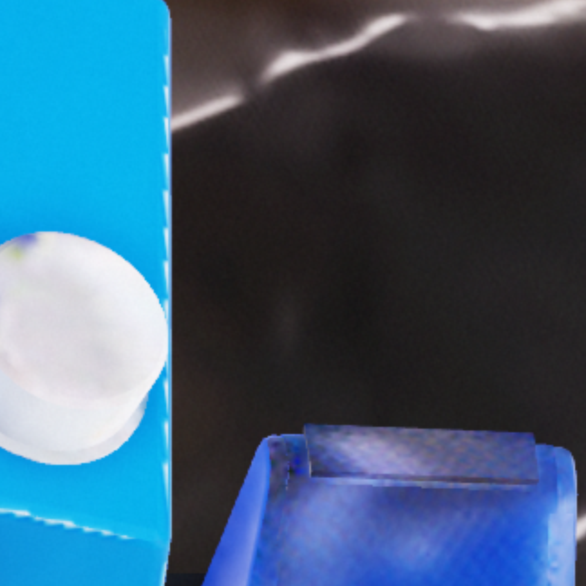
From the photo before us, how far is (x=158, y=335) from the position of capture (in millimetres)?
455

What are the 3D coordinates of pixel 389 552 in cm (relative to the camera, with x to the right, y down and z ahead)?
(1.7, 4.4, 59.7)

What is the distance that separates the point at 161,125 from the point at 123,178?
0.01 m

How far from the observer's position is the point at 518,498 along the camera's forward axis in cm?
59.4

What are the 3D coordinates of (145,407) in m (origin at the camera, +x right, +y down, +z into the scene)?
(-0.019, 0.015, 0.463)

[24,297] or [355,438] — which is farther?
[355,438]

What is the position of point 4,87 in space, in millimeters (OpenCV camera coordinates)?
(-40, -28, 483)

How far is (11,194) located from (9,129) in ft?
0.04

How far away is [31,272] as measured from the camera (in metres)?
0.45

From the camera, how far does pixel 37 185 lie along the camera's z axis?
1.564 ft

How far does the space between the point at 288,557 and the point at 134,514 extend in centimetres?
14.5

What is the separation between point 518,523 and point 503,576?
0.01m

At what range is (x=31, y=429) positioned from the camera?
17.68 inches

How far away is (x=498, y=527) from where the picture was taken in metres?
0.60

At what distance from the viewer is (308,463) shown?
0.59 metres

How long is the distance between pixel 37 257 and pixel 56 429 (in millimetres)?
23

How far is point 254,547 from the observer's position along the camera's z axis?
0.60 metres

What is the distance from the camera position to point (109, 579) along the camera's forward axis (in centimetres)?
46.1

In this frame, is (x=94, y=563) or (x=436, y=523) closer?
(x=94, y=563)
